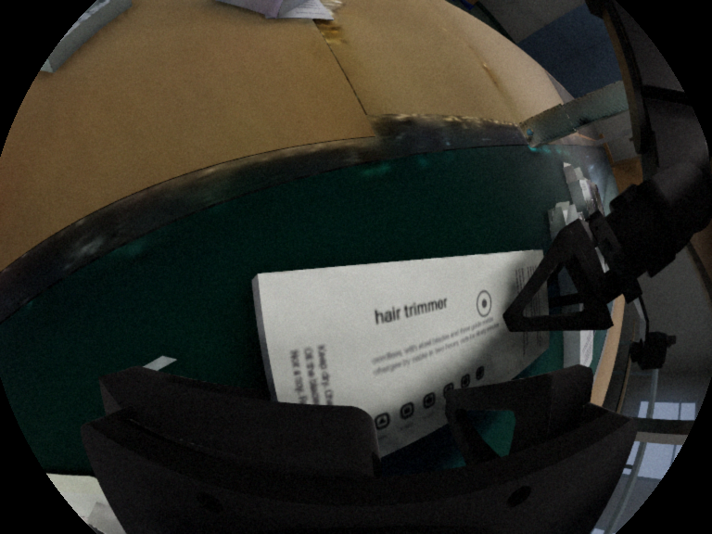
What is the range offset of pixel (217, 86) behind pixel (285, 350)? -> The gap is 23 mm.
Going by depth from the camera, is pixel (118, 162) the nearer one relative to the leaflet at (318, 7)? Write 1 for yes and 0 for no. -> 1
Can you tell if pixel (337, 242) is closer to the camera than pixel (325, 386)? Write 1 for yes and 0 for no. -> 0
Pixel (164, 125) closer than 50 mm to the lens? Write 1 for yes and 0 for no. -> 0
